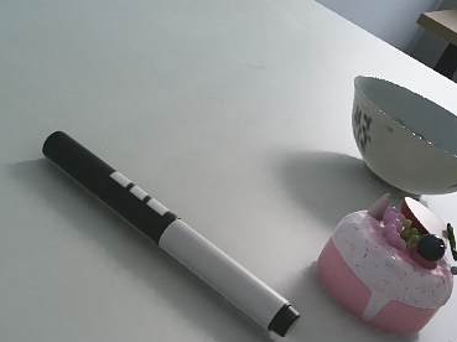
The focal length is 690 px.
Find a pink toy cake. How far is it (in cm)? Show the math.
Pixel: (374, 283)
Opposite edges: (336, 225), (447, 301)
Size in pixels = sqrt((447 - 336)**2 + (301 - 225)**2) = 135 px
Actual size ~ 6.6 cm
Distance = focal length * actual size / size in pixels = 690 * 6.6 / 135 = 33.7 cm
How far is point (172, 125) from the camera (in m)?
0.44
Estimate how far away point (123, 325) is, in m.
0.27
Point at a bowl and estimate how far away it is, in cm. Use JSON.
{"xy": [398, 138], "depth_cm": 46.9}
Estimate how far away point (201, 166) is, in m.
0.41
